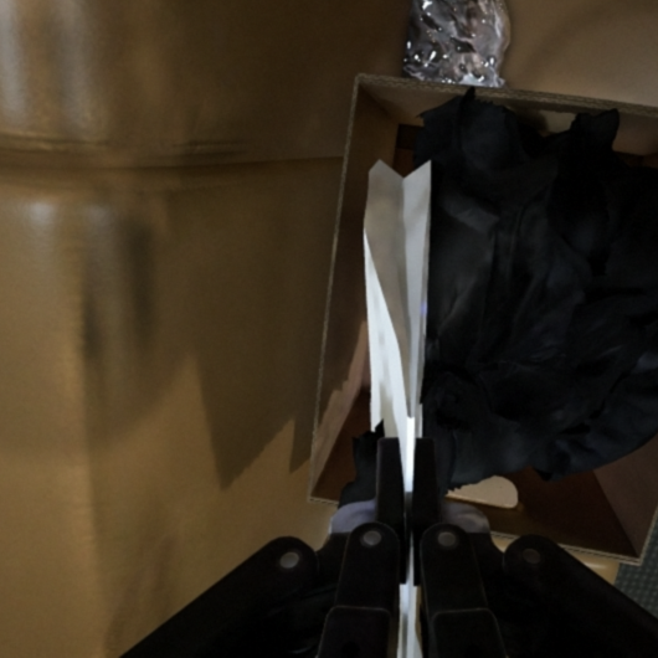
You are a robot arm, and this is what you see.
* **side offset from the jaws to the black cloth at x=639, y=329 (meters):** 0.164 to the right
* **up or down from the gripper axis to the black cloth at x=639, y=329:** down
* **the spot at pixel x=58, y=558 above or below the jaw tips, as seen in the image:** below
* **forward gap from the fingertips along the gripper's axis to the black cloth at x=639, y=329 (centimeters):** 19.3
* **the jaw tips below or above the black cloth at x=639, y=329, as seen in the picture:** below
